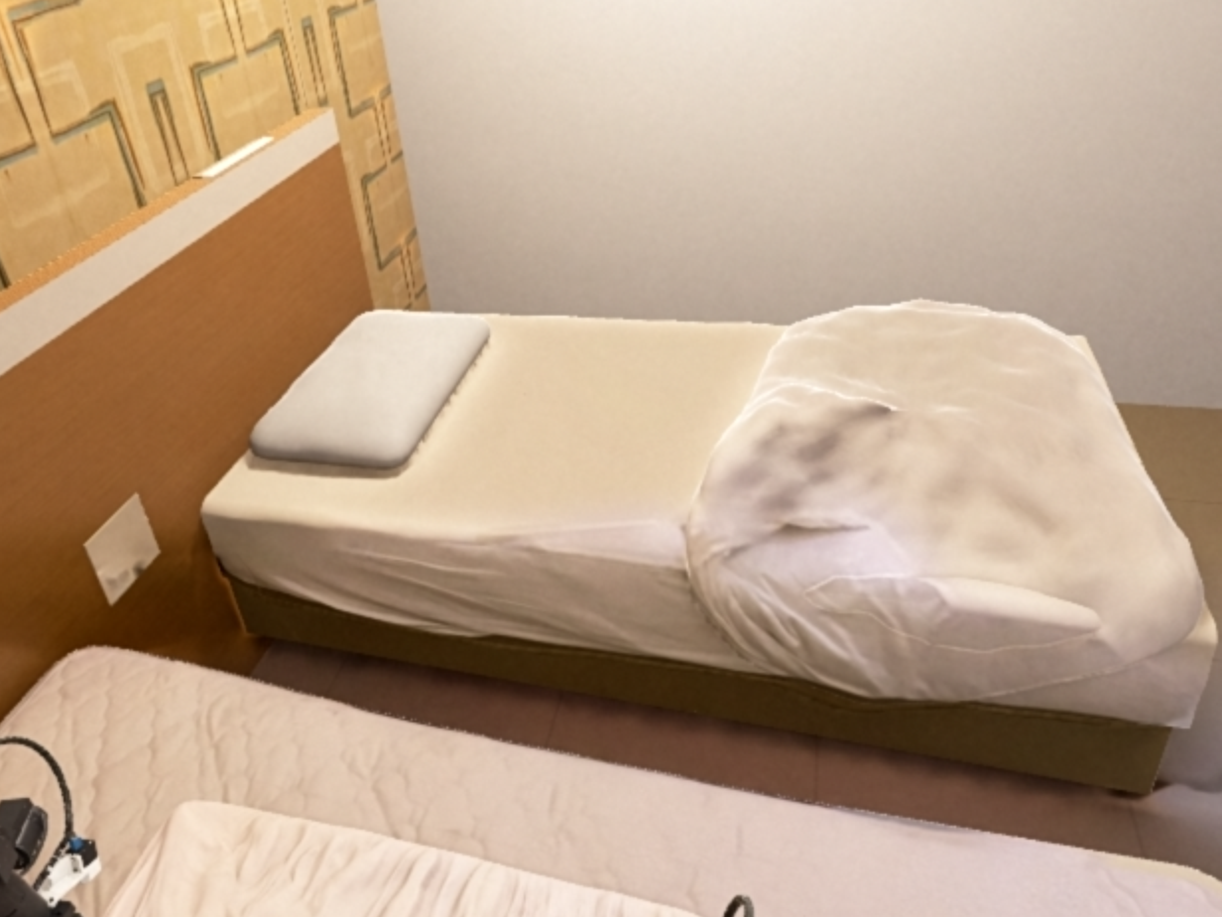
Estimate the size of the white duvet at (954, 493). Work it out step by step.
Physical size ≈ 87.4 cm
Opposite edges: (686, 549), (1136, 456)
Size in the image = √((1136 − 686)² + (549 − 456)²) = 460 px
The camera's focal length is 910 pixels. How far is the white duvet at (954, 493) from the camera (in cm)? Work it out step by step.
Distance = focal length × physical size ÷ size in the image = 910 × 87.4 ÷ 460 = 172.9 cm
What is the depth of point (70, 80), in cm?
187.6
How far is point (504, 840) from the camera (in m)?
1.32
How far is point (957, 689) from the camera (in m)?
1.67
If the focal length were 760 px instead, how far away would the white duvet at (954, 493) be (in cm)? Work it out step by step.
Distance = focal length × physical size ÷ size in the image = 760 × 87.4 ÷ 460 = 144.4 cm
